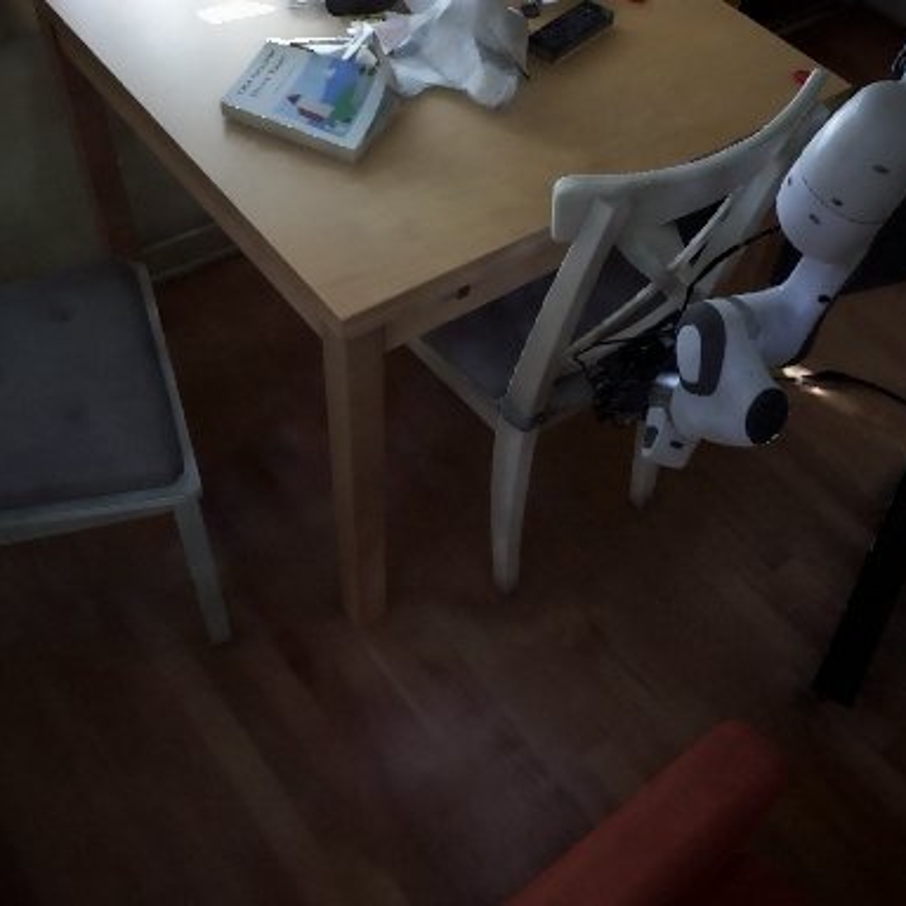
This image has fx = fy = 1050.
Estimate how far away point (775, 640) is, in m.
1.827
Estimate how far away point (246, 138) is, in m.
1.354
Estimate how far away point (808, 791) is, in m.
1.664
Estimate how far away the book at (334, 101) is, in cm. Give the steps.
Physical size ~ 20.3 cm
Edges: (245, 69), (388, 121)
Apparent size = sqrt((388 - 245)**2 + (121 - 69)**2) = 152 px
Depth = focal length * physical size / apparent size = 1050 * 20.3 / 152 = 140.2 cm
